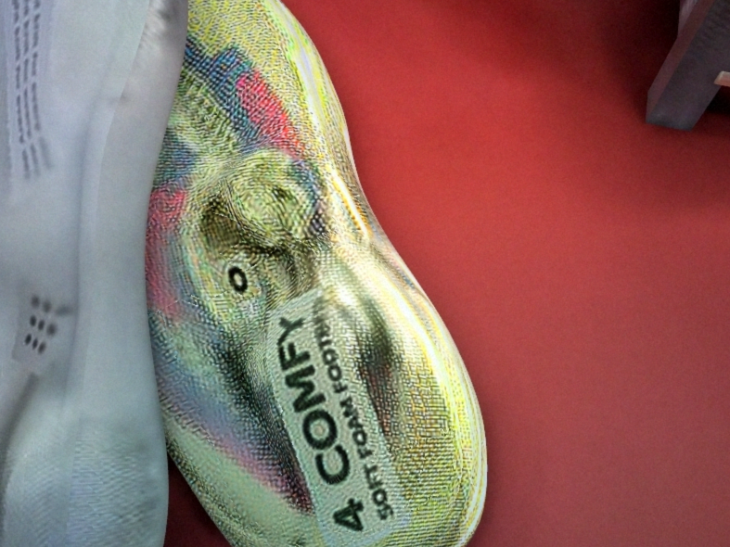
1. How far from the surface at (289, 451) is the surface at (313, 172)?
(A) 0.17 m (B) 0.08 m
(B)
2. How far into the scene is the surface at (313, 172), counting from the camera?
(A) 0.14 m (B) 0.23 m
(B)
3. Checking: how far is the surface at (378, 309) from my camera right now?
(A) 0.20 m (B) 0.10 m (C) 0.02 m (D) 0.05 m
(A)
4. Guess how far the surface at (463, 27) is from the lens.
(A) 0.08 m (B) 0.30 m (C) 0.15 m
(B)
5. Checking: how far is the surface at (289, 451) from my camera right now?
(A) 0.30 m (B) 0.19 m (C) 0.46 m (D) 0.71 m
(B)
6. What's the depth to the surface at (642, 311)?
(A) 0.56 m (B) 0.38 m (C) 0.84 m (D) 0.26 m
(D)
7. The surface at (378, 309) and the surface at (0, 258): distance?
(A) 0.13 m (B) 0.19 m (C) 0.09 m
(C)
8. The surface at (492, 499) or the surface at (0, 258), which one's closer?
(A) the surface at (492, 499) (B) the surface at (0, 258)
(B)
